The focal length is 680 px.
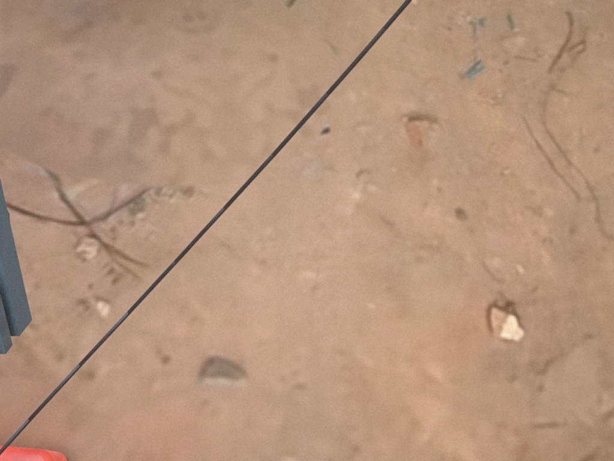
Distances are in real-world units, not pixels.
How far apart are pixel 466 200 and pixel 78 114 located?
258mm

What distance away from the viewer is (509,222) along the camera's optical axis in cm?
44.0

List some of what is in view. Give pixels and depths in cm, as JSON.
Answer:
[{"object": "thin dark grey wire", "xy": [310, 114], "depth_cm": 29.3}]

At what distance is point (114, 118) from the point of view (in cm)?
44.5

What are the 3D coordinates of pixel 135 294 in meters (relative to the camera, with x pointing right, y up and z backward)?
(-0.100, -0.037, -0.399)

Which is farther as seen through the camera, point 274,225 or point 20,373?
point 274,225

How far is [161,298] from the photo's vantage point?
15.74 inches

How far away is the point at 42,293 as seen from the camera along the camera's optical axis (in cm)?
39.8

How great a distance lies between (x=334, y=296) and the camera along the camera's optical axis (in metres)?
0.412

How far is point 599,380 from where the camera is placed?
40.7 cm

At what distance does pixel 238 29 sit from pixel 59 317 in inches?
8.94

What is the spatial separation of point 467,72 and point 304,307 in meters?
0.207

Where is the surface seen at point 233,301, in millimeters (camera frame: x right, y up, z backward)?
(-43, -42, -404)

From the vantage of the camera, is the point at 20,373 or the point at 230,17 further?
the point at 230,17

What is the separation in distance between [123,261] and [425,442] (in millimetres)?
204

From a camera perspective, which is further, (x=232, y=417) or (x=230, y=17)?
(x=230, y=17)

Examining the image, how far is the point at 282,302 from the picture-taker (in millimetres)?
406

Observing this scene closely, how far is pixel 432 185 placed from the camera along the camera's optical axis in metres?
0.447
